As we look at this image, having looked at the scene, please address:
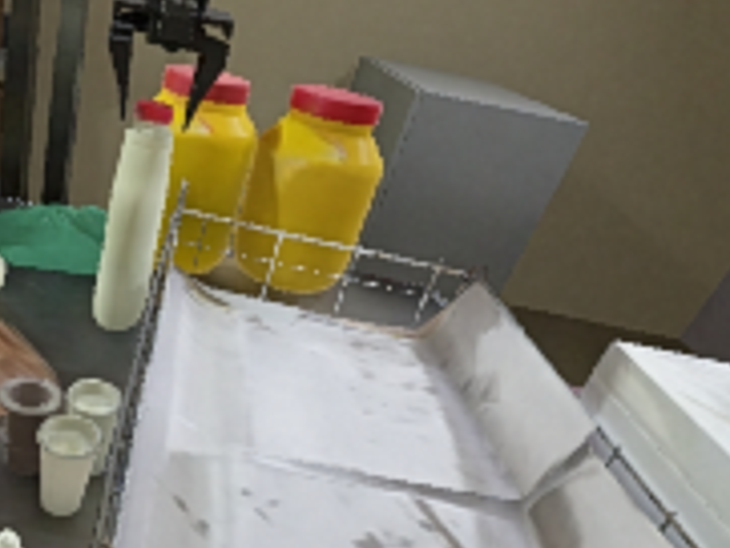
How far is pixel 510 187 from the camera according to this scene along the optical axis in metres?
2.231

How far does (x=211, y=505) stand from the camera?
441 millimetres

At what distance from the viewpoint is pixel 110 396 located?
0.443m

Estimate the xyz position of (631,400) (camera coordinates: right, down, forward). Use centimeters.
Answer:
(26.2, 15.2, 84.7)

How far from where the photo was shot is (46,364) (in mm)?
536

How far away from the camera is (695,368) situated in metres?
0.899

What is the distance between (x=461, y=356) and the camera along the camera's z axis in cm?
77.6

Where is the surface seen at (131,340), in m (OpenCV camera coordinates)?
(-0.252, 0.069, 0.632)

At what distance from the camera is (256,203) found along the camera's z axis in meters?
0.831

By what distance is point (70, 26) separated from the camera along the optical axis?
1138mm
